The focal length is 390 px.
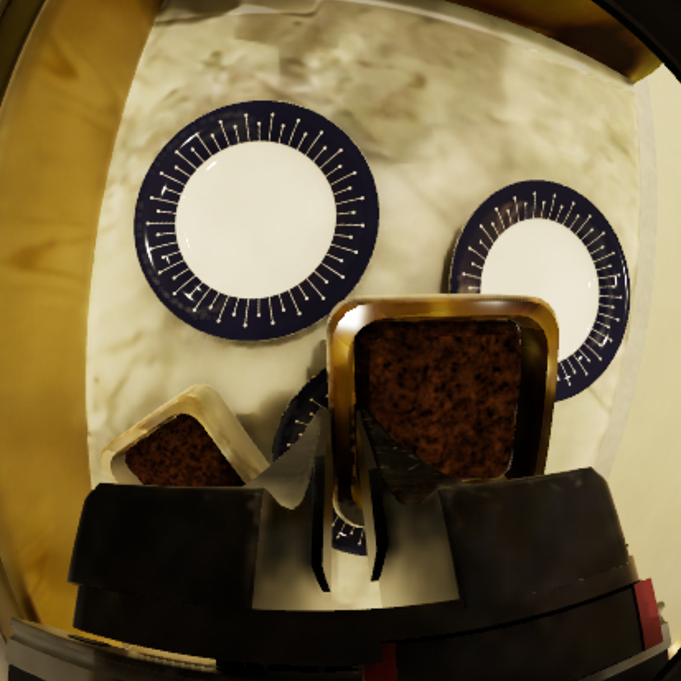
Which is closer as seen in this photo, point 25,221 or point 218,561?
point 218,561

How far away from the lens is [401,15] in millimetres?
217

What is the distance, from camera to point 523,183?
21.9 cm

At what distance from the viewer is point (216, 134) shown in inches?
8.30

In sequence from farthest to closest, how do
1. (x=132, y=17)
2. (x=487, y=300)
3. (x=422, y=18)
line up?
(x=422, y=18) → (x=132, y=17) → (x=487, y=300)

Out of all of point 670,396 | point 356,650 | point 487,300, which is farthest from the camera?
point 670,396

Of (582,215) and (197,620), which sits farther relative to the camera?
(582,215)

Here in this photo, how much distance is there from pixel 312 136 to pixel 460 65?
0.130m

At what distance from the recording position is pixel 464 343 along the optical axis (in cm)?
14.4

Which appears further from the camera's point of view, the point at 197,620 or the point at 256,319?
the point at 256,319

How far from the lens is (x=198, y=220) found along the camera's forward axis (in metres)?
0.226

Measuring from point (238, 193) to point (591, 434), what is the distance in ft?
1.044

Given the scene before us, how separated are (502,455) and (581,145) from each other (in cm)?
24.8

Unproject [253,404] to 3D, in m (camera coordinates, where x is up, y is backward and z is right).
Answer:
(-0.042, -0.246, -0.057)

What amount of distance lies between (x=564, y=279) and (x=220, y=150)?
0.249 meters

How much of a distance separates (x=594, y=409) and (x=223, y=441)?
0.905ft

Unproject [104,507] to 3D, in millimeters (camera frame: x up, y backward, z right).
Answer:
(-17, -32, -24)

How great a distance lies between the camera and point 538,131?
0.232 metres

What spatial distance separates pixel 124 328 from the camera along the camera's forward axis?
0.773 feet

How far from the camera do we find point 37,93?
0.417 feet

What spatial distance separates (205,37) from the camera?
0.695 ft

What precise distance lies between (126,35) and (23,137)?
0.122m

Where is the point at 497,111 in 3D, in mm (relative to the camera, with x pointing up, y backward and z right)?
(165, -230, 113)
